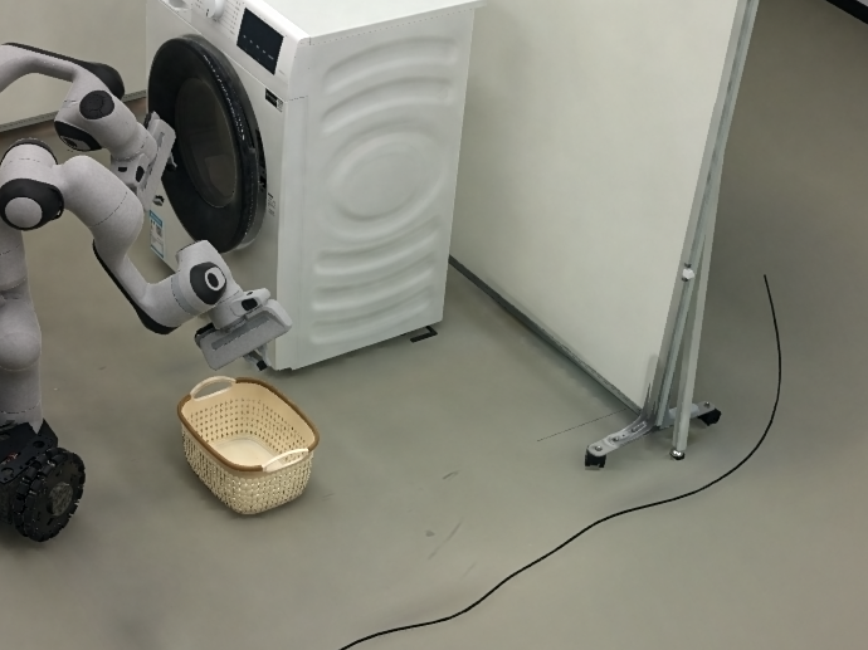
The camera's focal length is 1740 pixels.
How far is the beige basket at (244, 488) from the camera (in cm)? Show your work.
Actual size ≈ 32.6 cm
Opposite edges: (193, 388), (300, 495)
Apparent size = √((300 − 193)² + (495 − 388)²) = 151 px
Depth = focal length × actual size ÷ apparent size = 1740 × 32.6 ÷ 151 = 375.7 cm
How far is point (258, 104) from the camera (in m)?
3.69
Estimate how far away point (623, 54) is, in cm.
365.5
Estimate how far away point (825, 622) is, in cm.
363.0
